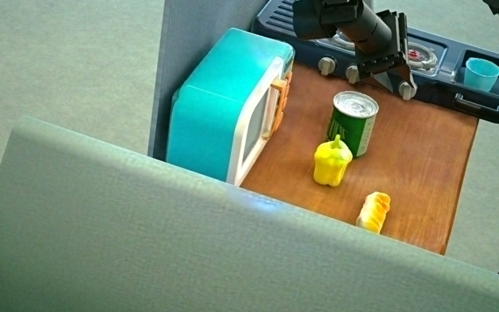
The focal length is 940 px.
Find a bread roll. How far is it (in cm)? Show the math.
Location: (366, 221)
Endpoints: (363, 206), (385, 216)
Span in the image = sqrt((385 - 363)^2 + (216 - 206)^2) = 24 px
Real span ≈ 3.5 cm
Distance from the camera = focal length * real span / span in the image = 940 * 3.5 / 24 = 137.1 cm
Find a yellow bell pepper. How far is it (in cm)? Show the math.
Location: (335, 158)
Endpoints: (319, 183), (341, 140)
Span in the image = sqrt((341 - 319)^2 + (183 - 140)^2) = 48 px
Real span ≈ 6.9 cm
Distance from the camera = focal length * real span / span in the image = 940 * 6.9 / 48 = 135.1 cm
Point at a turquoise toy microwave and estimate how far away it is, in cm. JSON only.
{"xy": [207, 143], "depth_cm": 126.2}
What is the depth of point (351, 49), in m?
1.630
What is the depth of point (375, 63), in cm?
151.1
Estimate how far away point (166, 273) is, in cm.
120.7
